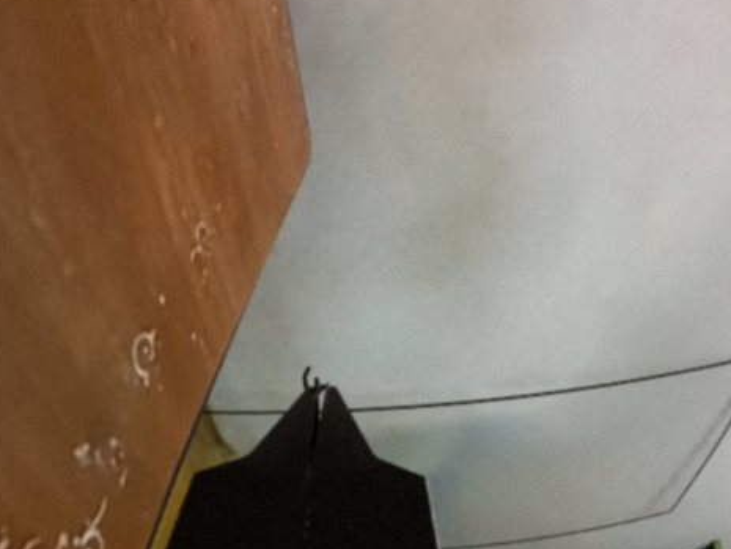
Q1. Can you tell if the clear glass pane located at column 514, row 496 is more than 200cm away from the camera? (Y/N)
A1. N

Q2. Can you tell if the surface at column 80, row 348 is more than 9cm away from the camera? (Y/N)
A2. Y

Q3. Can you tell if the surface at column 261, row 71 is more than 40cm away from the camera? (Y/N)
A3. N

